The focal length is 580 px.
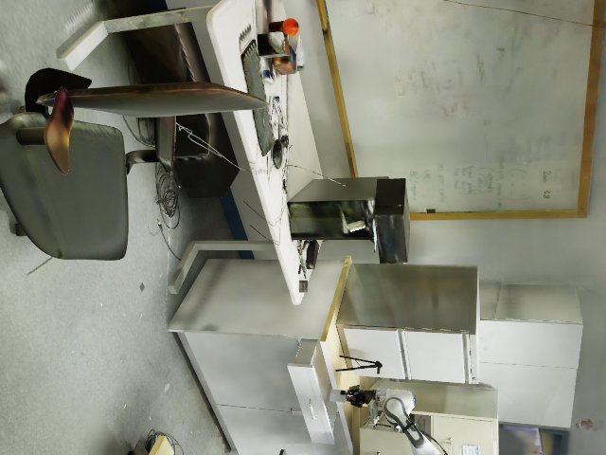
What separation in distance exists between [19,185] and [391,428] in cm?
214.3

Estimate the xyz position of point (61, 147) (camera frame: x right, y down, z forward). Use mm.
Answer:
(-638, -211, 1519)

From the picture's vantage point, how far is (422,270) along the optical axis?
309.2cm

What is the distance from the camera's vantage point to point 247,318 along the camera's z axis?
9.913ft

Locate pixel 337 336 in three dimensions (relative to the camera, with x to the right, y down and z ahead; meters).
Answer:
(0.178, 0.558, 2.965)

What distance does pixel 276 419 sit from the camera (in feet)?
10.871

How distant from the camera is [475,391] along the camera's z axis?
3588 mm

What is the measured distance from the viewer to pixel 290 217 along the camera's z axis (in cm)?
278.8

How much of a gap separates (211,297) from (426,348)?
120.5 cm

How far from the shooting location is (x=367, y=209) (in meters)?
2.656

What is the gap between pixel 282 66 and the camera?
8.571ft

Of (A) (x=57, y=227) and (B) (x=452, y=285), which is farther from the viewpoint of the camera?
(B) (x=452, y=285)

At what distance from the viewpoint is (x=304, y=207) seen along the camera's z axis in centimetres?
275.2

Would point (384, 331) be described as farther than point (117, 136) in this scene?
Yes

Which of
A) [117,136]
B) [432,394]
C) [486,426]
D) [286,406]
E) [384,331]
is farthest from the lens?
[432,394]

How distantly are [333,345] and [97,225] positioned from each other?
4.778 feet

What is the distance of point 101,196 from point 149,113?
32.2 cm
